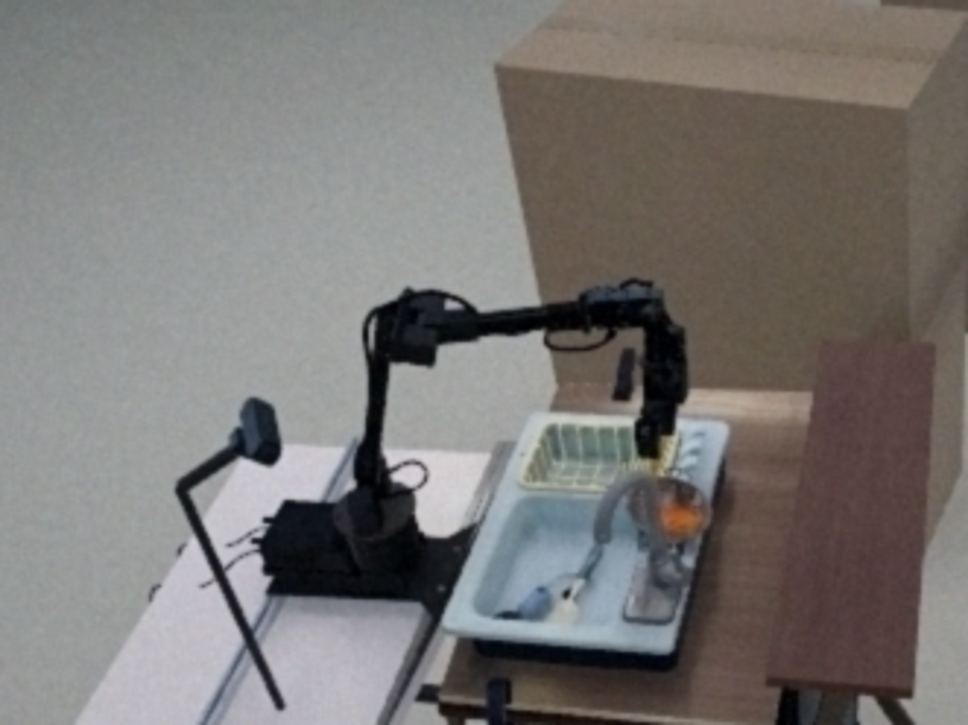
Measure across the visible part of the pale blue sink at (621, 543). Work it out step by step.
Real span ≈ 27.5 cm
Edges: (488, 510), (704, 564)
Span in the image = √((704 - 488)² + (564 - 510)²) = 223 px
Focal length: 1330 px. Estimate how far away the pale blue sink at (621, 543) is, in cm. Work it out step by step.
Depth = focal length · real span / span in the image = 1330 · 27.5 / 223 = 164.0 cm
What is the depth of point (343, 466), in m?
1.905
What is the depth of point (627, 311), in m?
1.450
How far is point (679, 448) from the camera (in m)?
1.680
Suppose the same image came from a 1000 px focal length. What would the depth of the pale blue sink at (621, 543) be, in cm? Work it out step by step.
Depth = focal length · real span / span in the image = 1000 · 27.5 / 223 = 123.3 cm
